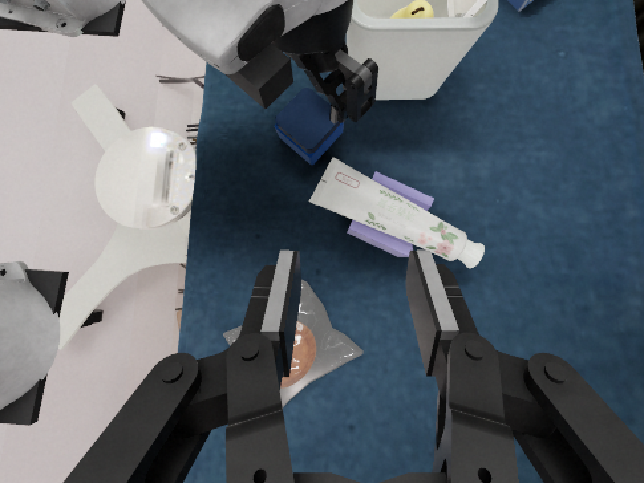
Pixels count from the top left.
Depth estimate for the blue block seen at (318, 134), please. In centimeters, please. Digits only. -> 40.5
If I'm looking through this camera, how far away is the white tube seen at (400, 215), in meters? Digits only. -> 0.378
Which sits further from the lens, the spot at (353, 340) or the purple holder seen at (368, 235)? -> spot at (353, 340)
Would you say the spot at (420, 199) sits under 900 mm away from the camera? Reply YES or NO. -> YES
